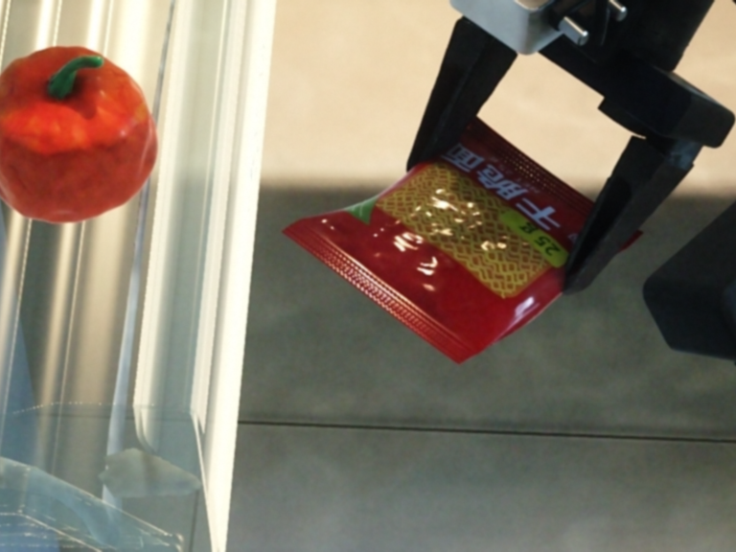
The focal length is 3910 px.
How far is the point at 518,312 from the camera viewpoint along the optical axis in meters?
1.495

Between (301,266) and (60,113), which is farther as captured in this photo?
(301,266)

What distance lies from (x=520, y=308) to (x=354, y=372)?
1219mm

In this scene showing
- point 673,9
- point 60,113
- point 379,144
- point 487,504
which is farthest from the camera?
point 379,144

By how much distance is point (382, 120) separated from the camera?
112.06 inches

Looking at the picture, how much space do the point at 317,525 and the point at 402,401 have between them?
11.6 cm

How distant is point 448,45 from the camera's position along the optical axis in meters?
1.535

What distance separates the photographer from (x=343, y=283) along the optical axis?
9.053 ft

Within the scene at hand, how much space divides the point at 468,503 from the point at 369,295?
3.831 feet

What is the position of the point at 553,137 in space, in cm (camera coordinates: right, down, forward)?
(13.4, -10.0, 283.0)

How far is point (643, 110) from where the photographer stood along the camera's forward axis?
1.479 m

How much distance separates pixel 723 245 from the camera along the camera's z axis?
4.110 ft

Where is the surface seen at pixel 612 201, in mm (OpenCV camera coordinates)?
(94, -29, 1504)

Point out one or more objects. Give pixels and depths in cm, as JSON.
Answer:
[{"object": "red vegetable", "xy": [49, 160], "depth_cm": 168.6}]

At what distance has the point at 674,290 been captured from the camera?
4.088 ft

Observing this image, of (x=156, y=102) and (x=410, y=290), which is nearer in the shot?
(x=410, y=290)

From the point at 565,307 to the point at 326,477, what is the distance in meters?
0.217

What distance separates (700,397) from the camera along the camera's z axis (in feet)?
8.818
